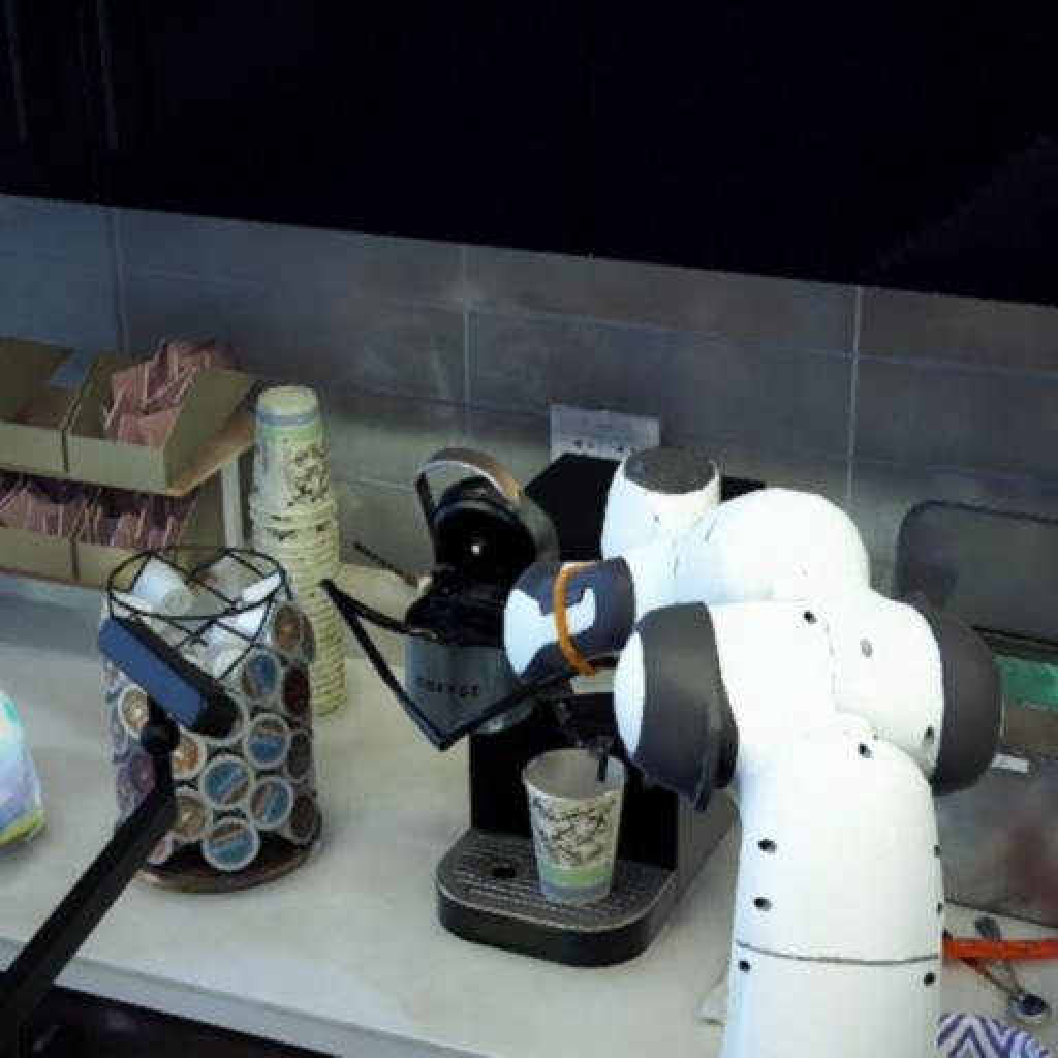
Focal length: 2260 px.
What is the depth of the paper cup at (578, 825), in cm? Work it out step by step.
Real span ≈ 7.5 cm
Endpoints: (531, 818), (617, 832)
Apparent span = √((617 − 531)² + (832 − 818)²) = 87 px
Distance = focal length × real span ÷ apparent span = 2260 × 7.5 ÷ 87 = 194.8 cm
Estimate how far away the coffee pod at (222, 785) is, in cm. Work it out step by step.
Real span ≈ 4.9 cm
Endpoints: (206, 802), (246, 762)
Apparent span = √((246 − 206)² + (802 − 762)²) = 57 px
Distance = focal length × real span ÷ apparent span = 2260 × 4.9 ÷ 57 = 194.3 cm
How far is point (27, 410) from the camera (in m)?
2.390
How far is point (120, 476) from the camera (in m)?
2.201
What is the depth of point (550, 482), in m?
2.071
